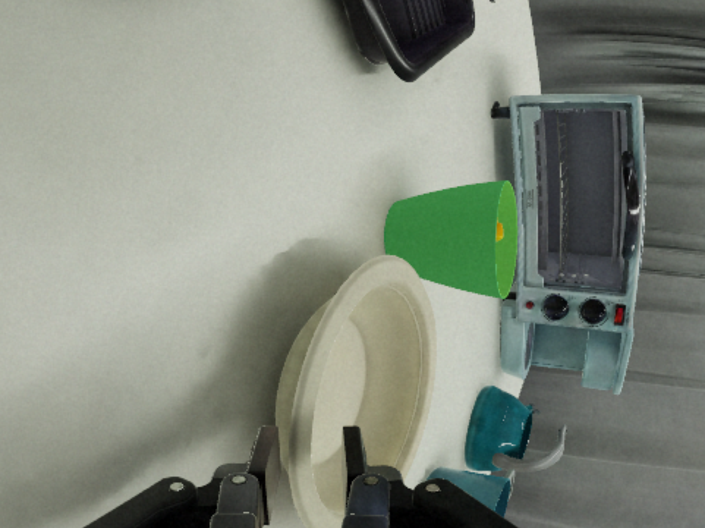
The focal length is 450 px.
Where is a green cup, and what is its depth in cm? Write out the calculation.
Pixel: (443, 226)
Edges: (450, 187), (450, 287)
Span in the image = 287 − 187 = 100 px
Physical span ≈ 6.5 cm
Depth = focal length × physical span ÷ span in the image = 450 × 6.5 ÷ 100 = 29.2 cm
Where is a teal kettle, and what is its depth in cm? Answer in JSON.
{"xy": [497, 424], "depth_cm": 53.9}
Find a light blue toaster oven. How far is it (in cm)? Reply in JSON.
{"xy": [588, 210], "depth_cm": 50.7}
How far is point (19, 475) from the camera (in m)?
0.111
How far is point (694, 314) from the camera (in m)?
1.204
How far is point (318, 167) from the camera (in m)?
0.232
